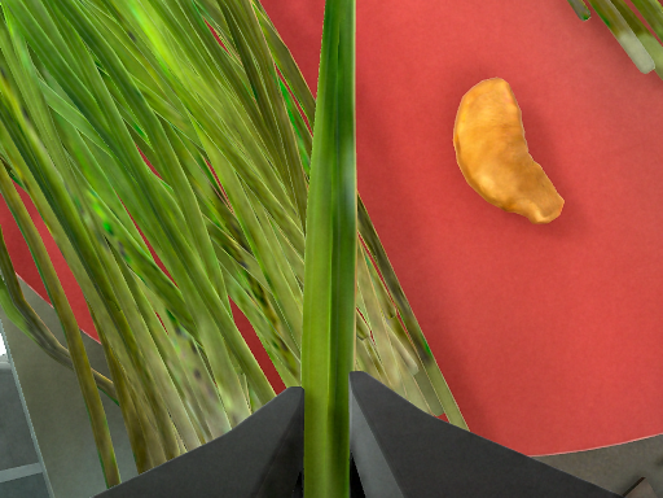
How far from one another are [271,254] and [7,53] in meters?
0.094

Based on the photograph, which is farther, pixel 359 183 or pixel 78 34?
pixel 359 183

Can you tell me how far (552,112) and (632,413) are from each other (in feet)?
0.313

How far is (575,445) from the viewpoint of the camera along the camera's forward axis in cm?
18.6

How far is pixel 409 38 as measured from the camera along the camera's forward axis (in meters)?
0.215

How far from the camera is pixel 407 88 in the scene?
0.211 m

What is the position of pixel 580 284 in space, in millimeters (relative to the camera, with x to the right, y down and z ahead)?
(76, 11, 196)

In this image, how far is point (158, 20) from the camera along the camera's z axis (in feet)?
0.610

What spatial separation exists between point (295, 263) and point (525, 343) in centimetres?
7.3

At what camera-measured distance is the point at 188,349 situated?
17.2 centimetres

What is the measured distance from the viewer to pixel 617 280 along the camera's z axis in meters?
0.196

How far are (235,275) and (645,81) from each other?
0.480ft

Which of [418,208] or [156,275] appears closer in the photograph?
[156,275]

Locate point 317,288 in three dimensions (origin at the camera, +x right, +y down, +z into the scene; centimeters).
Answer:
(-0.2, 0.6, 10.6)

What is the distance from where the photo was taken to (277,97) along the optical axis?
0.171 m

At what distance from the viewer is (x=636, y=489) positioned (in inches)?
11.61

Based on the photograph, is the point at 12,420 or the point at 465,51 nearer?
the point at 465,51
